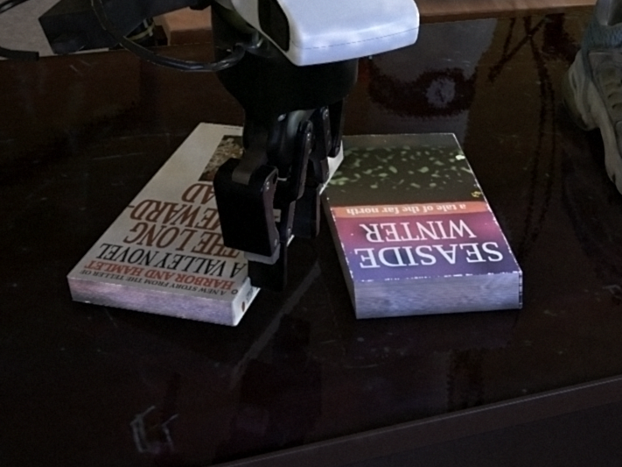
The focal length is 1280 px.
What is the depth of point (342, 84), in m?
0.67
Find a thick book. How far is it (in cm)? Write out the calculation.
Pixel: (379, 211)
Edges: (329, 229), (495, 218)
Size in pixels = √((495 - 329)² + (229 - 218)²) = 166 px
Actual size ≈ 10.7 cm
Distance from the camera = focal length × actual size / size in pixels = 1280 × 10.7 / 166 = 82.5 cm
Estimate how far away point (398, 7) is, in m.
0.60
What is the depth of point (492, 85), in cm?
106.6
